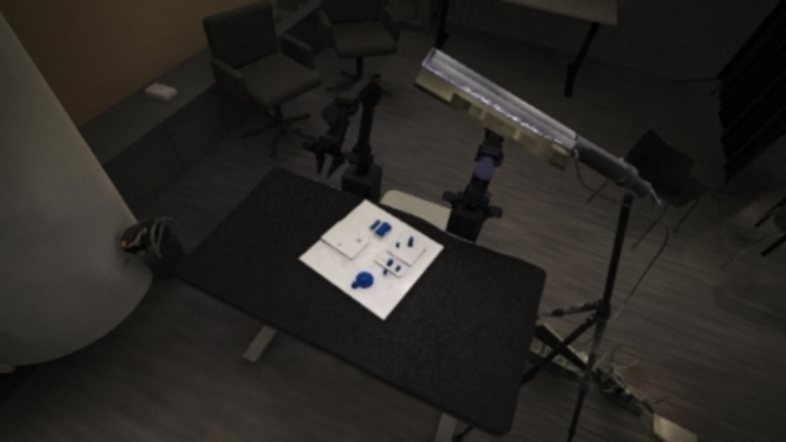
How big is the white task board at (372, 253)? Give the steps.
True span ≈ 38.0 cm
Endpoints: (333, 225), (413, 283)
Span in the image = √((413 − 333)² + (283 − 225)²) = 99 px
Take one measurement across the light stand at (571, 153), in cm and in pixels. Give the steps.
True span ≈ 61.7 cm
Endpoints: (420, 65), (659, 205)
Span in the image = √((659 − 420)² + (205 − 65)²) = 277 px
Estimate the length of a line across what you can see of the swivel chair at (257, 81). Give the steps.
True span ≈ 64.4 cm
Endpoints: (225, 91), (314, 65)
Span in the image = √((314 − 225)² + (91 − 65)²) = 93 px
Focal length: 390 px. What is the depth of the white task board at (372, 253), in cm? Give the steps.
Depth = focal length × true span / span in the image = 390 × 38.0 / 99 = 149.7 cm
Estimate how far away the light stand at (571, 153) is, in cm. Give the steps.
Depth = focal length × true span / span in the image = 390 × 61.7 / 277 = 86.9 cm
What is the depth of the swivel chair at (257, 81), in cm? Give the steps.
Depth = focal length × true span / span in the image = 390 × 64.4 / 93 = 270.1 cm
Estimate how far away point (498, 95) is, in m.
0.780
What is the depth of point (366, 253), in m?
1.424
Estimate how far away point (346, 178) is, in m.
1.689
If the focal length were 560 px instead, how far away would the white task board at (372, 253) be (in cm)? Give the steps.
Depth = focal length × true span / span in the image = 560 × 38.0 / 99 = 214.9 cm
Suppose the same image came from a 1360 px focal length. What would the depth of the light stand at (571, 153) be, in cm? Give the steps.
Depth = focal length × true span / span in the image = 1360 × 61.7 / 277 = 302.9 cm
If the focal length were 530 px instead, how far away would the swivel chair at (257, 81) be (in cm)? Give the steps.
Depth = focal length × true span / span in the image = 530 × 64.4 / 93 = 367.0 cm
